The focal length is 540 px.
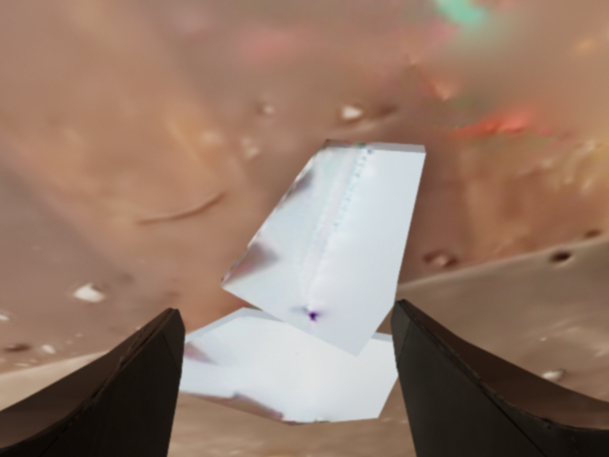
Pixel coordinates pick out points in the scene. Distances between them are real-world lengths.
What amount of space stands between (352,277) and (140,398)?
0.206ft

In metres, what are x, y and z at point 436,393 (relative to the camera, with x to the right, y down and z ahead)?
(0.027, 0.034, 0.111)

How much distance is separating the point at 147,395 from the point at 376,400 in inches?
4.66

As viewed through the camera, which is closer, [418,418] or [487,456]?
[487,456]

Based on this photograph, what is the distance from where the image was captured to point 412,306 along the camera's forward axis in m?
0.138

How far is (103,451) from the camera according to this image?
0.093 m

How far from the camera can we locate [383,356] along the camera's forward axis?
0.608 ft

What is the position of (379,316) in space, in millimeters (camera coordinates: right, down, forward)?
(22, 26, 161)

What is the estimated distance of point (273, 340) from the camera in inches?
6.90

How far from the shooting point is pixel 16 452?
6.6 cm

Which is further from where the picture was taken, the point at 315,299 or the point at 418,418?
the point at 315,299

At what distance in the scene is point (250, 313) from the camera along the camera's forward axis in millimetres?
165

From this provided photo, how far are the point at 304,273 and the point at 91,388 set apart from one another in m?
0.067

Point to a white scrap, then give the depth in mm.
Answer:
(332, 242), 138 mm

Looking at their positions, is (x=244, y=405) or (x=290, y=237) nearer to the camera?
(x=290, y=237)

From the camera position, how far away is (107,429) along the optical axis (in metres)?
0.094

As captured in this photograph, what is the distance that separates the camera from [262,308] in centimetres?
15.9

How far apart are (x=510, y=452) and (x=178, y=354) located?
9.2 centimetres
